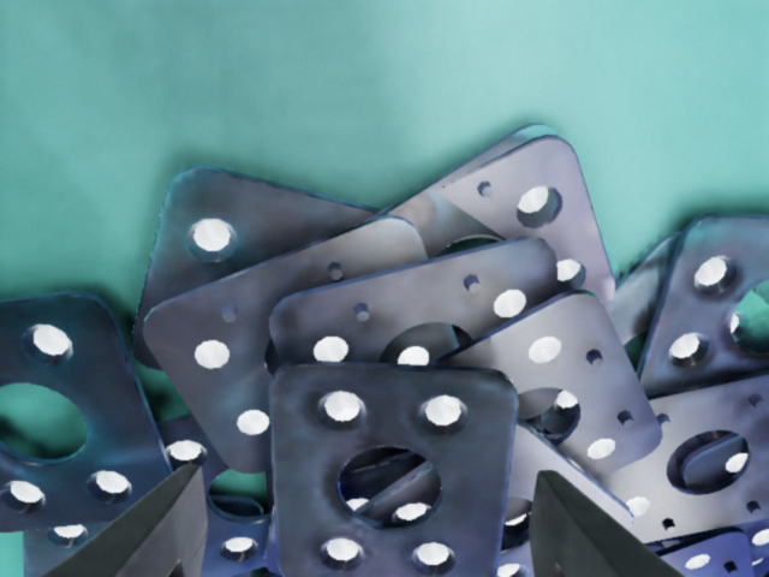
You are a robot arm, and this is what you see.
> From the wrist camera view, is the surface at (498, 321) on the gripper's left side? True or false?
false
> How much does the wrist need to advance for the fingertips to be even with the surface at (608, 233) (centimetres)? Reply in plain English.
The forward offset of the surface at (608, 233) from the gripper's fingertips along the gripper's axis is 4.7 cm.
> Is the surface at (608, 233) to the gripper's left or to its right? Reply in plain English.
To center on the surface at (608, 233), the arm must translate right.
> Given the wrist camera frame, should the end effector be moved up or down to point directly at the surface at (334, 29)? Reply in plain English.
In the wrist camera image, pointing straight at the surface at (334, 29) requires the gripper to move up.
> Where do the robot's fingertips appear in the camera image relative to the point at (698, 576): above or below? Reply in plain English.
In the camera image, the robot's fingertips are above the point at (698, 576).
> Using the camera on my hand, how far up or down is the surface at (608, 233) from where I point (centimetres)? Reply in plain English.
Seen from the wrist camera, the surface at (608, 233) sits off the gripper axis vertically, at 2.7 cm up.
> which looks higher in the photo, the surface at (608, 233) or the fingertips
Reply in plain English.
In the photo, the surface at (608, 233) appears higher than the fingertips.
